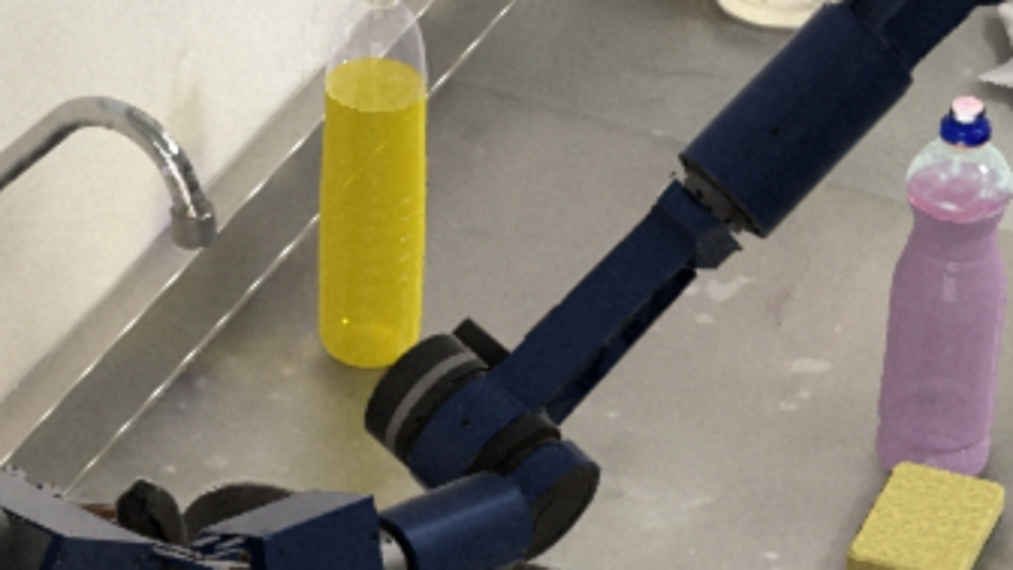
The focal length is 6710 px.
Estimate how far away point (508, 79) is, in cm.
395.0
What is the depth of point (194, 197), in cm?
314.6
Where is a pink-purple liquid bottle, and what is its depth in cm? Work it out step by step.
Location: (927, 423)
Edge pixels: (889, 300), (1003, 312)
Apparent span = sqrt((1003 - 889)^2 + (312 - 300)^2) = 115 px
Physical span ≈ 6.1 cm
Depth = focal length * physical span / apparent span = 6710 * 6.1 / 115 = 355.9 cm
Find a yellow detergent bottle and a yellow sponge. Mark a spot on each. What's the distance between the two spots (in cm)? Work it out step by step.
Yellow detergent bottle: pixel (366, 206), depth ≈ 363.0 cm
Yellow sponge: pixel (933, 508), depth ≈ 357.6 cm
Offset in the image plane ≈ 34.5 cm
Depth offset = 363.0 - 357.6 = 5.4 cm
Total distance = sqrt(offset in the image plane^2 + depth offset^2) = sqrt(34.5^2 + 5.4^2) = 34.9 cm
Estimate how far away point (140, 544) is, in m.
2.764
